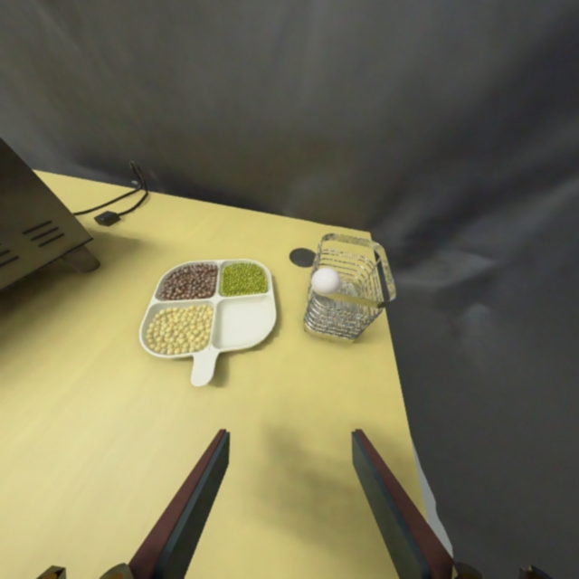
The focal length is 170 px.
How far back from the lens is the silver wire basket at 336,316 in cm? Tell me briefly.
Somewhere near 25.6 centimetres.
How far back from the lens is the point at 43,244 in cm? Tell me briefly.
Somewhere near 21.8 centimetres.
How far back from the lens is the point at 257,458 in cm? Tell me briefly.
Somewhere near 15.6 centimetres.
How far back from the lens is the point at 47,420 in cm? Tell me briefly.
Somewhere near 15.9 centimetres.
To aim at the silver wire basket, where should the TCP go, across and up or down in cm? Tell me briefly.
Move the gripper 7.1 centimetres right and 7.8 centimetres up.
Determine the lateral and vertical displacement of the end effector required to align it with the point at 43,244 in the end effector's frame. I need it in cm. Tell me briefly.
Shift 31.8 centimetres left and 17.2 centimetres up.
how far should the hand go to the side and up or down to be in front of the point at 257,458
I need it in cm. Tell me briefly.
Slide 3.1 centimetres left and 4.8 centimetres down.
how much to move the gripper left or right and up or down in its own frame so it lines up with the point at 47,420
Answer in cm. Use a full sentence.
It's 22.9 centimetres left and 1.5 centimetres down in the gripper's frame.
